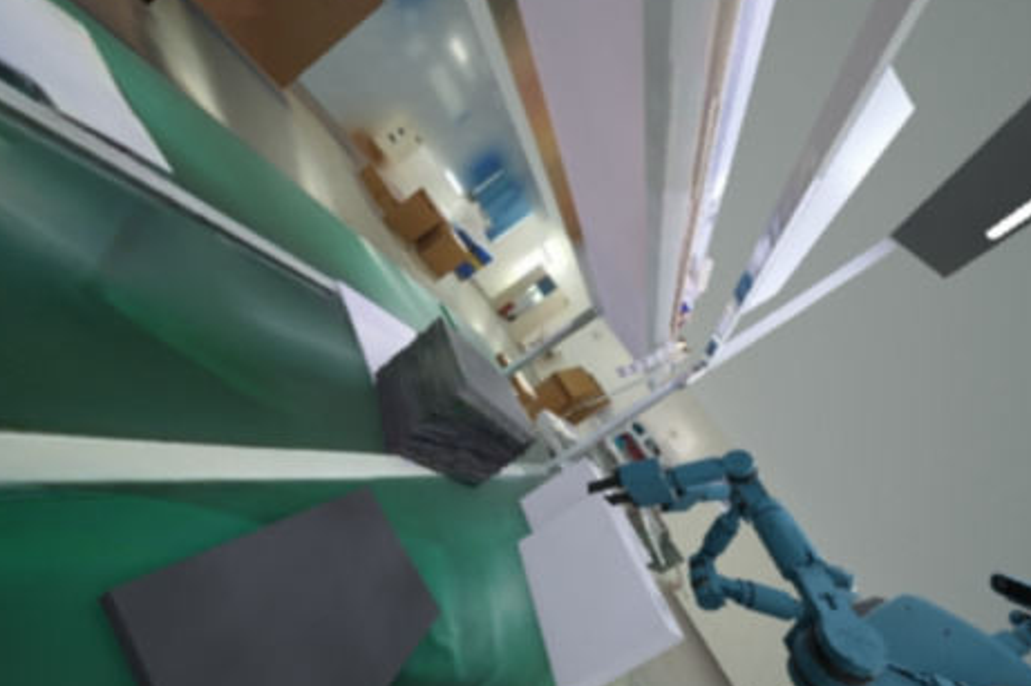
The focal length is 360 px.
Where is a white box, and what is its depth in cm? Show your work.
Location: (613, 597)
Endpoints: (538, 622), (644, 565)
Apparent size = √((644 - 538)² + (622 - 565)²) = 120 px
Physical size ≈ 22.5 cm
Depth = focal length × physical size / apparent size = 360 × 22.5 / 120 = 67.5 cm
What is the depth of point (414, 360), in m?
0.643
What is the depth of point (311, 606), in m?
0.325
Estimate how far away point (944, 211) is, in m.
1.095
